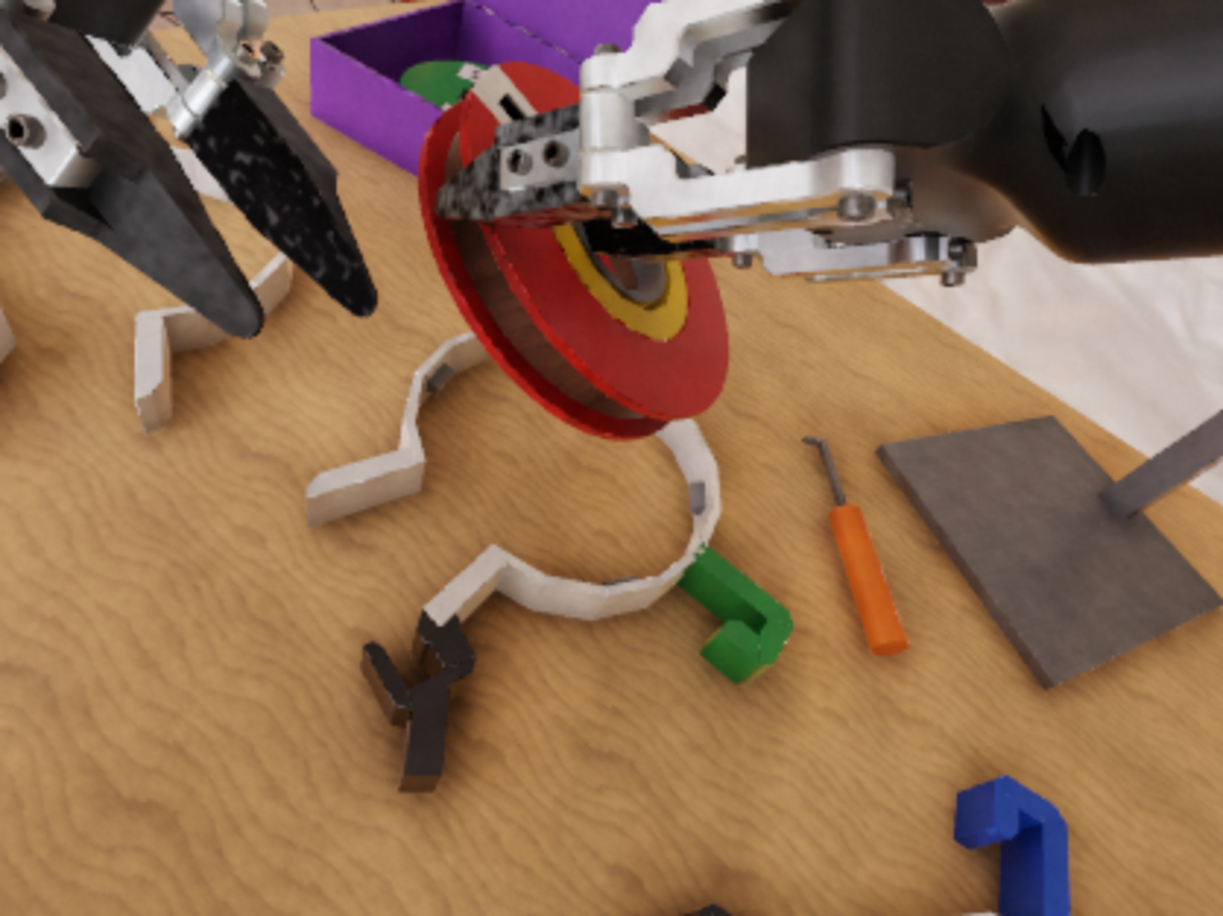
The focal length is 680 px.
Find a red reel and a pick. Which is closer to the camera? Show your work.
Red reel: pixel (645, 396), depth: about 19.6 cm
Pick: pixel (876, 613), depth: about 32.7 cm
Comparison: 19.6 < 32.7
Closer: red reel
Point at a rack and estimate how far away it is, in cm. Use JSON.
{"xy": [1072, 583], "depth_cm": 38.9}
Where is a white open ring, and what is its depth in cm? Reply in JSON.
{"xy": [715, 583], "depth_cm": 30.4}
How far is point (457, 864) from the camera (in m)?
0.225
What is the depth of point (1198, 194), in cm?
9.5
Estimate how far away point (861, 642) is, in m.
0.331
